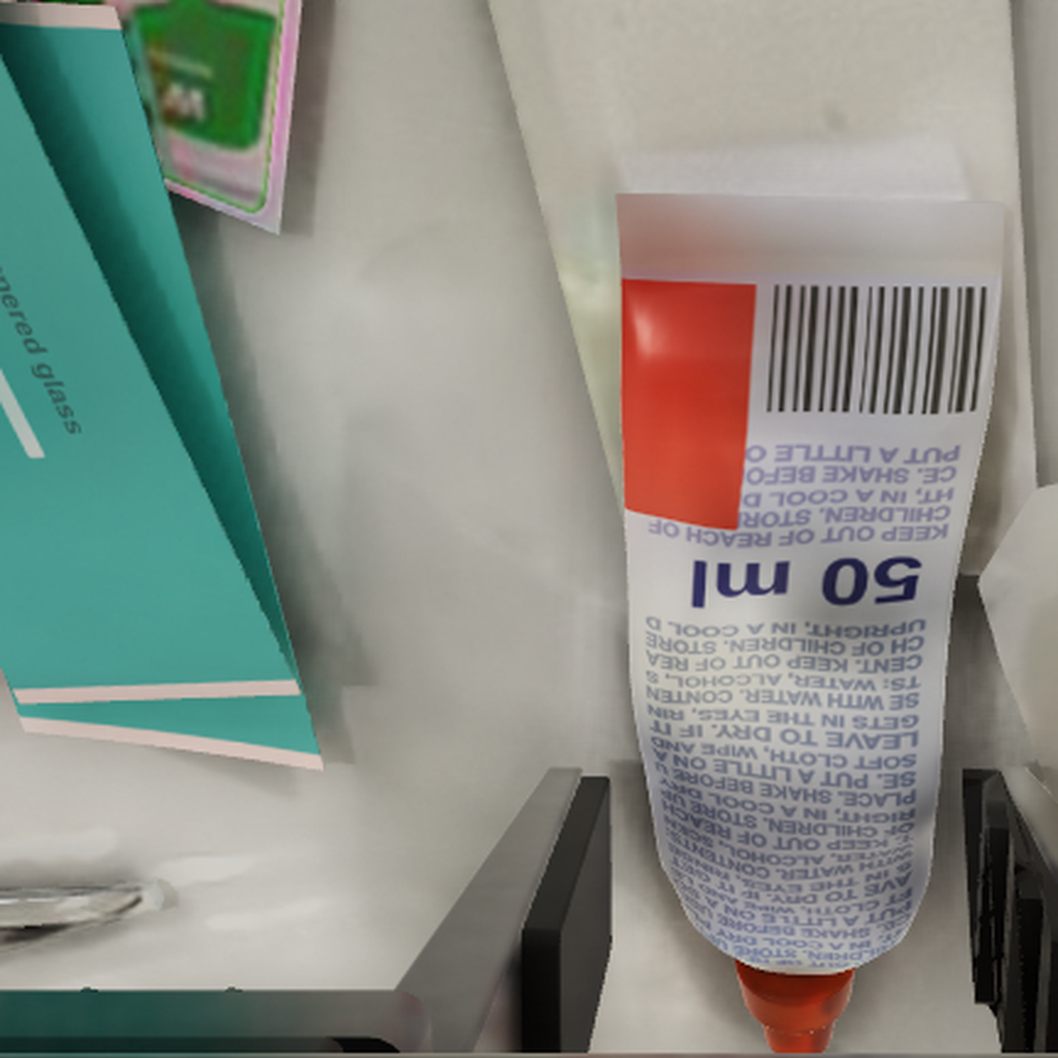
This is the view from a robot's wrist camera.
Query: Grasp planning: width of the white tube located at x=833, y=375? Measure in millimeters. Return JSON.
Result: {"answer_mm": 32}
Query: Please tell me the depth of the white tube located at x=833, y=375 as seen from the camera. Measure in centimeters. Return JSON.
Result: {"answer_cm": 14.4}
